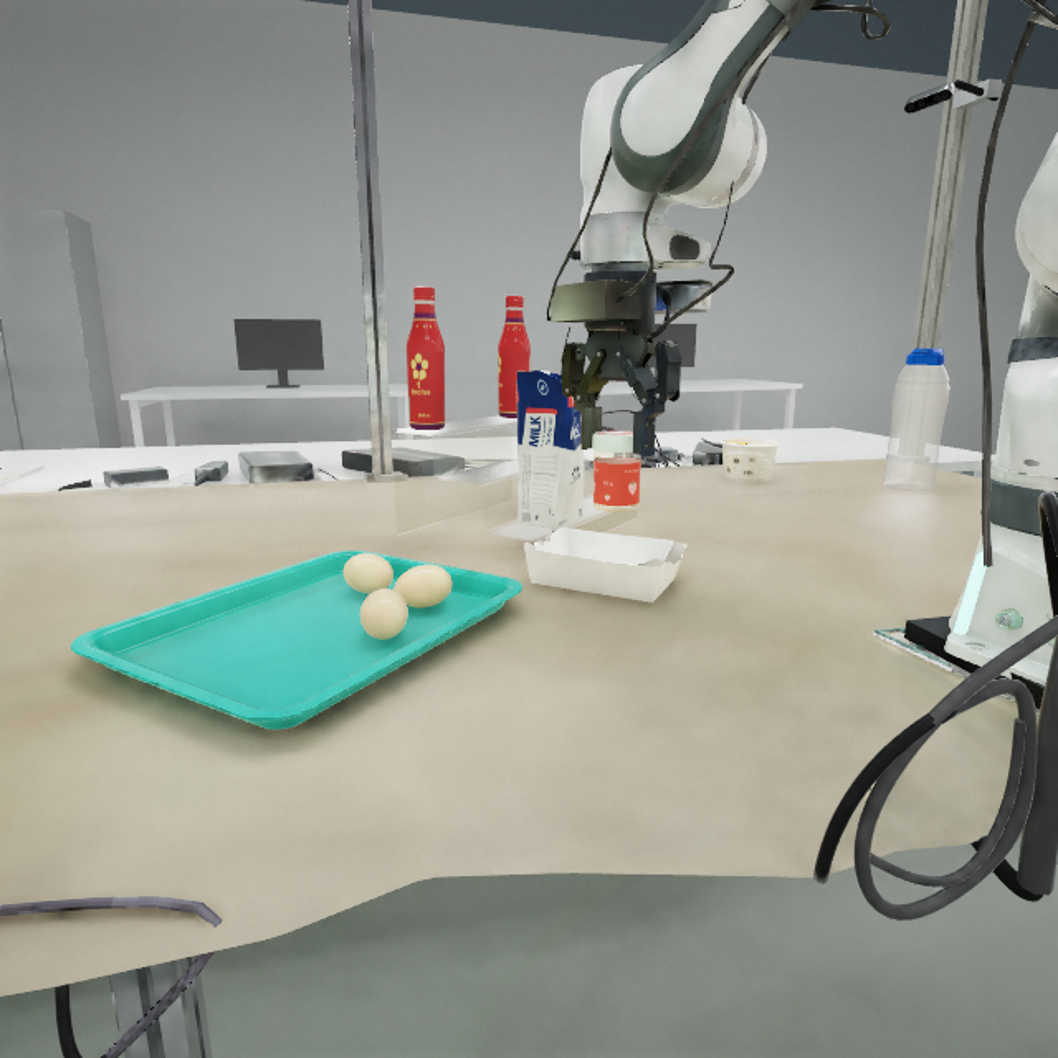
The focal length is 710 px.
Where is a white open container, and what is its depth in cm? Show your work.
Position in the image: (655, 581)
Opposite edges: (529, 571), (676, 571)
Span in pixels = 676 - 529 = 147 px
Physical span ≈ 16.2 cm
Depth = focal length · physical span / span in pixels = 710 · 16.2 / 147 = 78.2 cm
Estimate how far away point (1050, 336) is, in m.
0.573
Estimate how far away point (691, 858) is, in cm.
37.3
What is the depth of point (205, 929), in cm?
32.7
